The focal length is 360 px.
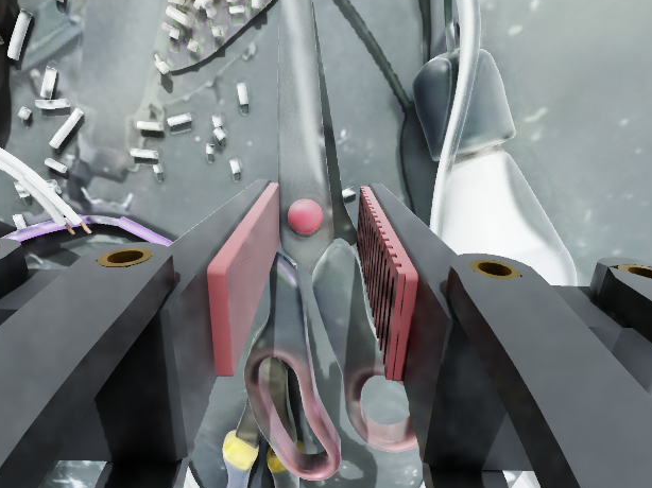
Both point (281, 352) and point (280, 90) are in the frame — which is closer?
point (280, 90)

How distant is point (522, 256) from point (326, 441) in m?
0.116

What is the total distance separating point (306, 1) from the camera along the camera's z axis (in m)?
0.101

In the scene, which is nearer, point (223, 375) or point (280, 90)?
point (223, 375)

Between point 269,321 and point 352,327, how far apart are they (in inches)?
1.19

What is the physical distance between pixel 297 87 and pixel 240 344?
7.8cm

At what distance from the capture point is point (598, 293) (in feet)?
0.154

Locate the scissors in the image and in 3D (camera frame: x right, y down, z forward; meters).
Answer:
(304,223), at (-0.007, -0.007, 0.121)

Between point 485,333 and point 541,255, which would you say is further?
point 541,255

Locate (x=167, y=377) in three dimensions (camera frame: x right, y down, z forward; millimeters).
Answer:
(-20, 17, 45)

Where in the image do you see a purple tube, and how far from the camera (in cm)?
(103, 220), 20.4 cm

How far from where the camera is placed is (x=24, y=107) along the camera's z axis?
0.192m

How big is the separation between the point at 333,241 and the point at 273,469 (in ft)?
0.610

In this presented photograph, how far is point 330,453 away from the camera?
0.488 feet

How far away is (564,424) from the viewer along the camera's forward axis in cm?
2.3

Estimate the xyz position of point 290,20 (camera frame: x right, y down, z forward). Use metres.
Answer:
(-0.010, -0.064, 0.103)

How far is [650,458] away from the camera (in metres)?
0.021

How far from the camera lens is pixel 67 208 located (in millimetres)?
171

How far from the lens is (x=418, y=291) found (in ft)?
0.183
